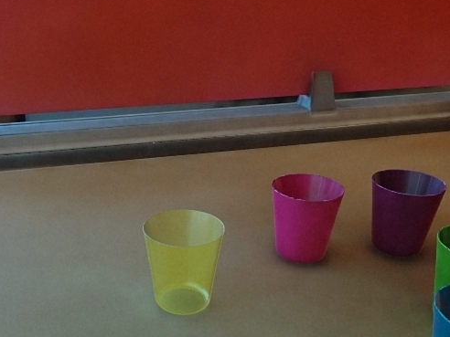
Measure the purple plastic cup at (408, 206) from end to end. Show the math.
Real span ≈ 10.5 cm
Edge pixels: (407, 256), (409, 169)
Span in the image = √((409 − 407)² + (256 − 169)²) = 87 px
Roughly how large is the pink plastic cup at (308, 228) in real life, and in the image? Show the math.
Real span ≈ 10.5 cm
Edge pixels: (308, 174), (308, 263)
Span in the image = 263 − 174 = 89 px
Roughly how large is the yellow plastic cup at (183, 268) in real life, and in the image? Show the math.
Real span ≈ 10.6 cm
Edge pixels: (183, 209), (183, 314)
Span in the image = 314 − 209 = 105 px
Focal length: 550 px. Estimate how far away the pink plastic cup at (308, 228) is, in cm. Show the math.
Depth = focal length × real span ÷ span in the image = 550 × 10.5 ÷ 89 = 64.9 cm
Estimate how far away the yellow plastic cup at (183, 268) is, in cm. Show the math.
Depth = focal length × real span ÷ span in the image = 550 × 10.6 ÷ 105 = 55.5 cm
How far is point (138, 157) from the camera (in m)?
0.967
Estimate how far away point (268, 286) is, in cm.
58.5
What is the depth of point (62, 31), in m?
0.881
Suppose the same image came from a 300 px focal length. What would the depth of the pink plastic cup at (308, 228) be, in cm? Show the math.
Depth = focal length × real span ÷ span in the image = 300 × 10.5 ÷ 89 = 35.4 cm
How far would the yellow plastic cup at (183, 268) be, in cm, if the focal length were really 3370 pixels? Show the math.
Depth = focal length × real span ÷ span in the image = 3370 × 10.6 ÷ 105 = 340.2 cm
